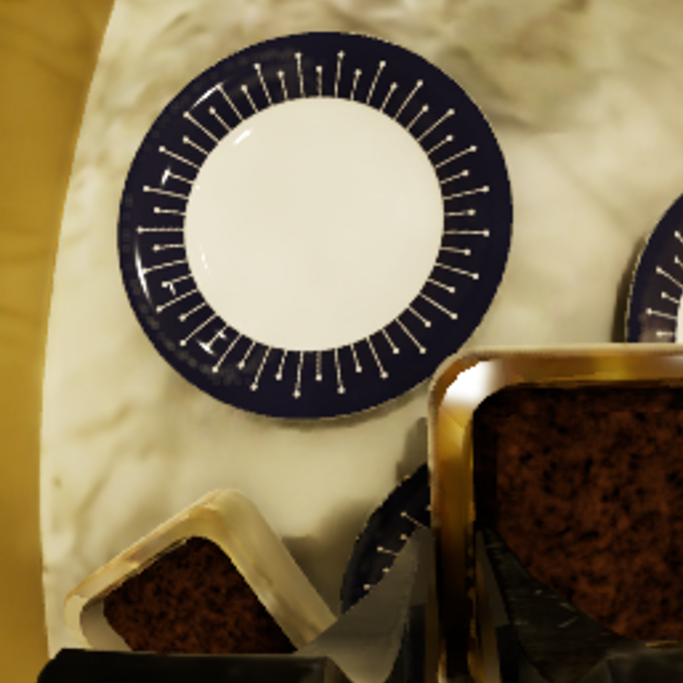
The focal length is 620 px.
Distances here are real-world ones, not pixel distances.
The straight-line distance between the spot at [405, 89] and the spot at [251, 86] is 6.0 cm.
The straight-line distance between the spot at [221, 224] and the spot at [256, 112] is 4.7 cm.
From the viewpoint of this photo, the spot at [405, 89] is 22.7 cm away.
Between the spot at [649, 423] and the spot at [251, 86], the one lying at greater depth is the spot at [251, 86].
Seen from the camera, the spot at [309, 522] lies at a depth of 24.5 cm.
